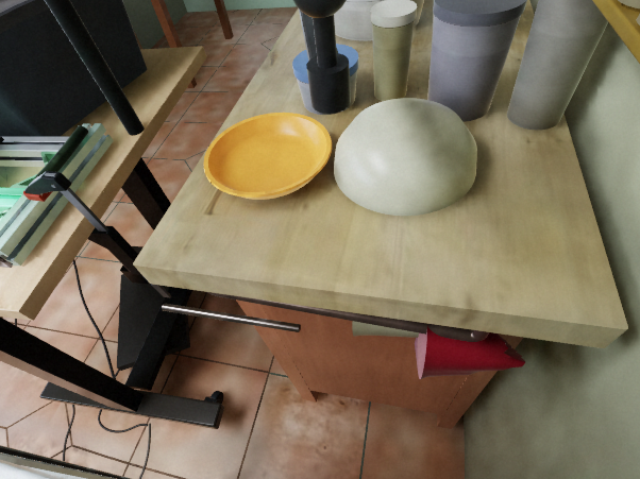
The camera's distance to the orange bowl at (245, 153) comes out to 56.0 centimetres.
The spot at pixel (70, 298) sits deeper in the scene than the tub at (557, 32), by 111.6 centimetres.
The image puts the spot at pixel (164, 204) at a depth of 117.1 centimetres.
Comparing how far the spot at pixel (160, 330) and the upturned pale bowl at (397, 147) are from the camera, the farther is the spot at pixel (160, 330).
Comparing how far the spot at pixel (31, 237) and the spot at pixel (354, 340) are from the camera, the farther is the spot at pixel (354, 340).
Of the spot at pixel (55, 452) and the spot at pixel (396, 395), the lower depth value goes to the spot at pixel (396, 395).
